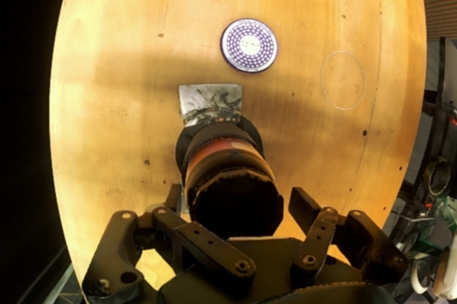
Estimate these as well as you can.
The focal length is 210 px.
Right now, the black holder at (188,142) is 0.083 m from the gripper tips.
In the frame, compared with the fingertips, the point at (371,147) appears higher.
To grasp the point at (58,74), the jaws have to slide left.
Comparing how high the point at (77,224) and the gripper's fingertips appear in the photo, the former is lower.
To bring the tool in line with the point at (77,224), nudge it left.
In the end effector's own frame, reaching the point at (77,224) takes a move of 0.224 m left, 0.110 m down and 0.093 m forward.
